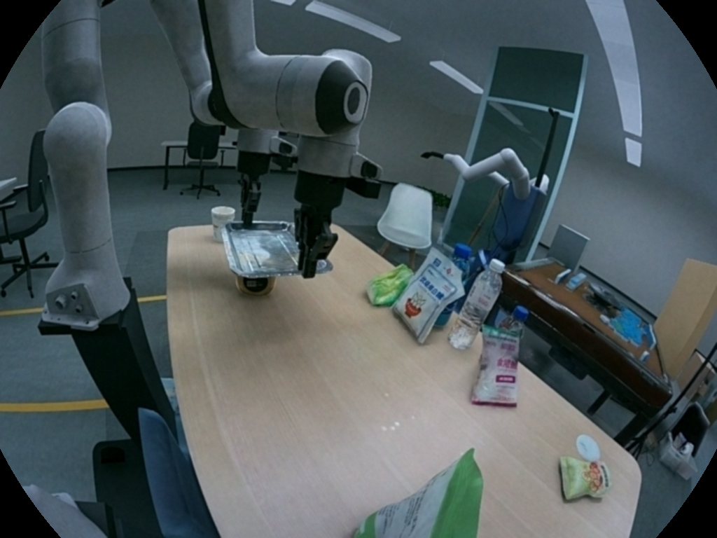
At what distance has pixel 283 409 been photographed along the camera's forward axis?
0.37 meters

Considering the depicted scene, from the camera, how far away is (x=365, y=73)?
11.82 inches

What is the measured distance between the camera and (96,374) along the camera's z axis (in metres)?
0.38

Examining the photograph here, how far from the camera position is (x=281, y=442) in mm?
315

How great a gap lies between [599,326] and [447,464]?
3.270ft

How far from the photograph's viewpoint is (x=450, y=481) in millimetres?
182

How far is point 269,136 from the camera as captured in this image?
0.50 metres

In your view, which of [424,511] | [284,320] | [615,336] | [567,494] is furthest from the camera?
[615,336]

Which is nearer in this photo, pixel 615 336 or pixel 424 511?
pixel 424 511

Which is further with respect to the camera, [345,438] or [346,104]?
[345,438]

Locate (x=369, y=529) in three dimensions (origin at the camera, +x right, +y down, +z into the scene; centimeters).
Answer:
(1.1, 27.1, 19.6)

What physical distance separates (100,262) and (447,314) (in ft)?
2.45

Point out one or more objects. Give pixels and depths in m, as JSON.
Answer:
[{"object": "silver tray", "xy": [245, 246], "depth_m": 0.525}, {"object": "white sugar bag", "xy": [426, 300], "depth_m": 0.588}, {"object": "clear water bottle", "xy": [489, 285], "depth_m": 0.517}, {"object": "white round disc", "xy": [585, 450], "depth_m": 0.337}]

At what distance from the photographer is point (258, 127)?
285 millimetres

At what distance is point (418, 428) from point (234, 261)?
0.41m

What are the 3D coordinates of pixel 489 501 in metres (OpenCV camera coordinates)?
(0.189, 0.335, 0.267)

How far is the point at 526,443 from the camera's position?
0.37 meters

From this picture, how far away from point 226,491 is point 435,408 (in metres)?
0.35
